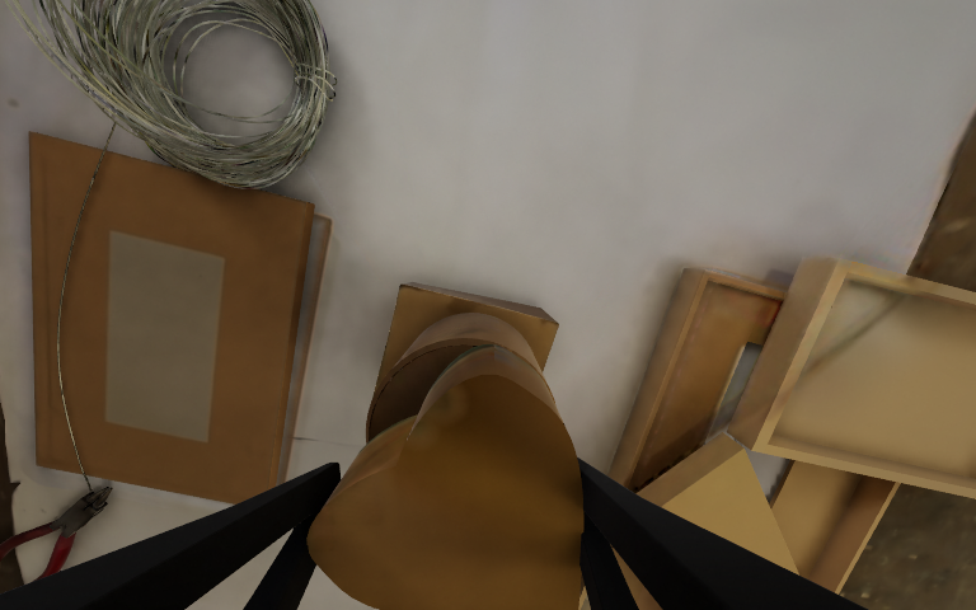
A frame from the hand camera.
Q: Along the gripper's pointing direction, would the red handled needle nose pliers lie beyond a 28 cm advance?
A: no
Q: Need to align with the red handled needle nose pliers: what's my horizontal and vertical correction?
A: 30.1 cm to the left, then 12.6 cm down
